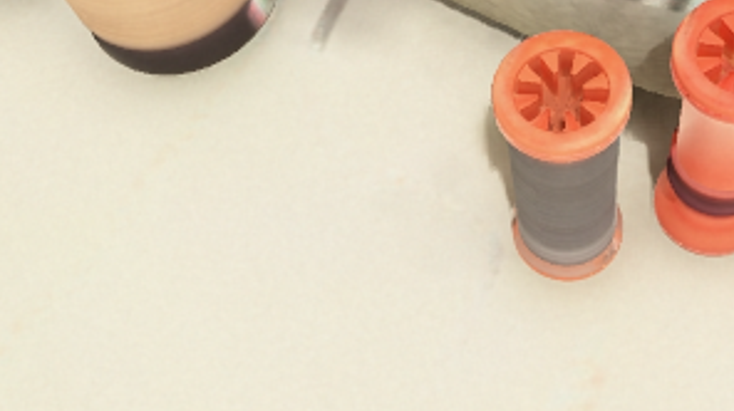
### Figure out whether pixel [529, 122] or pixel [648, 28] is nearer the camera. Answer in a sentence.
Pixel [529, 122] is closer to the camera.

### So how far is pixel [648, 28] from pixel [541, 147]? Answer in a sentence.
I'd say 5.0 cm.

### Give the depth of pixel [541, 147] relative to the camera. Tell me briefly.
Close to 17.7 cm.

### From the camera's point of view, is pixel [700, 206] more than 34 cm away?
No

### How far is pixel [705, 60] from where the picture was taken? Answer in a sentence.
It's 17.8 cm away.

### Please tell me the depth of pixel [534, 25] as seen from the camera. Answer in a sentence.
It's about 23.3 cm away.

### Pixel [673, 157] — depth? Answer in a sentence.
I'd estimate 20.8 cm.

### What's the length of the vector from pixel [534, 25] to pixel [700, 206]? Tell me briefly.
Around 4.8 cm.

